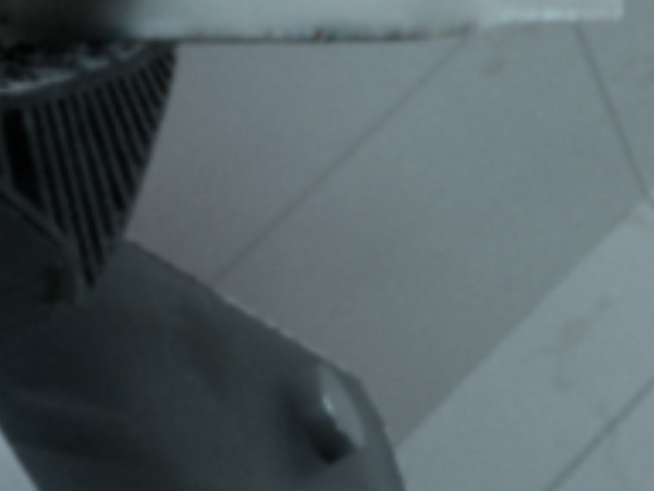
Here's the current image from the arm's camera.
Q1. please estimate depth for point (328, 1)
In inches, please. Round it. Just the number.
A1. 7

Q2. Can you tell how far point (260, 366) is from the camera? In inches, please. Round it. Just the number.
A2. 34

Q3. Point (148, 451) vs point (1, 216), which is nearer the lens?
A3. point (1, 216)

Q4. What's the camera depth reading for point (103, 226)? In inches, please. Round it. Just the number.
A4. 7

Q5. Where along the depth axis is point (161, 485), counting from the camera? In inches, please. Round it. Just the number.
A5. 26

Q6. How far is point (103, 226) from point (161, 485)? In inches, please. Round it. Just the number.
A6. 19

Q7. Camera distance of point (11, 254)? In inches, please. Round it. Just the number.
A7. 6

